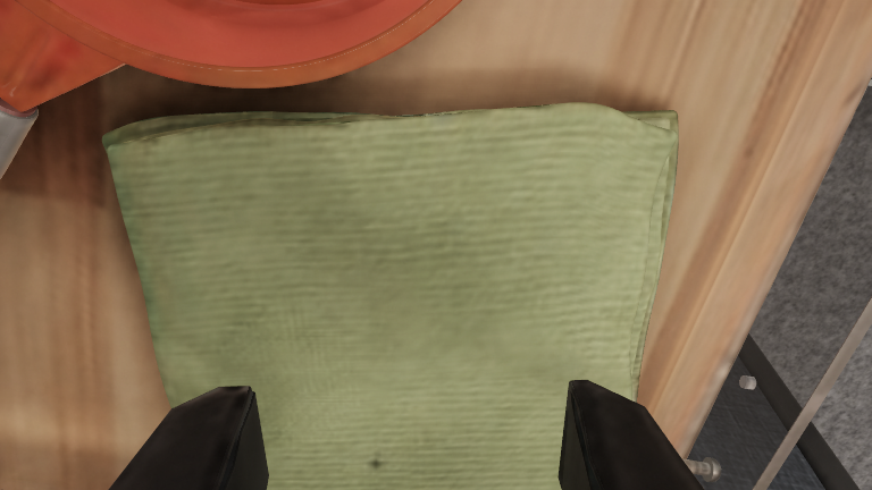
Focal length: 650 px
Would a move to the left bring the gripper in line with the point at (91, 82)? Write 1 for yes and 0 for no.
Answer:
1
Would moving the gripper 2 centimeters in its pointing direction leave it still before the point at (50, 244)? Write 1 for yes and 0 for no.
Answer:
1
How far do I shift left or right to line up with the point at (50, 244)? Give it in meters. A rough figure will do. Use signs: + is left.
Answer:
0.08
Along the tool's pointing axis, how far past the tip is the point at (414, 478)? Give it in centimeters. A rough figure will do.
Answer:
2
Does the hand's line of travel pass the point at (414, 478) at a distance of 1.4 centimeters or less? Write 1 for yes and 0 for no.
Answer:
0
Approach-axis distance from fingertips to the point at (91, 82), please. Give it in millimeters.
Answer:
33
